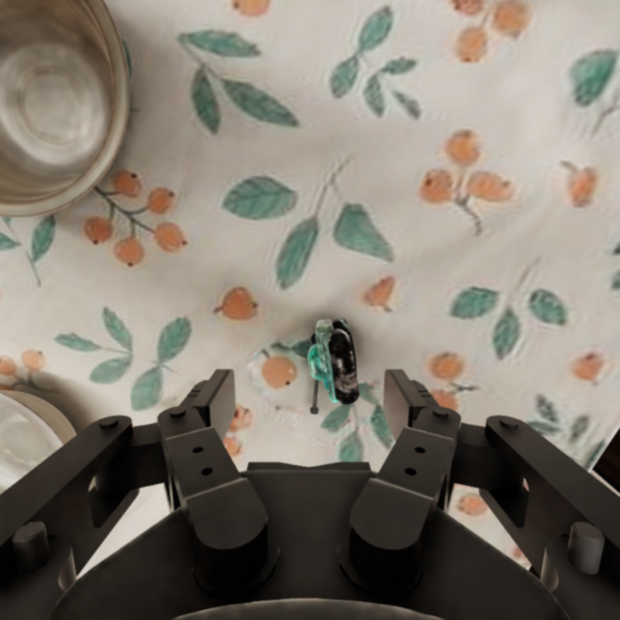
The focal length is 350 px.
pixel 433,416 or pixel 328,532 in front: pixel 328,532
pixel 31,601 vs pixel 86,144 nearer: pixel 31,601
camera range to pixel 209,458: 0.08 m
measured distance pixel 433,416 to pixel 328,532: 0.05 m
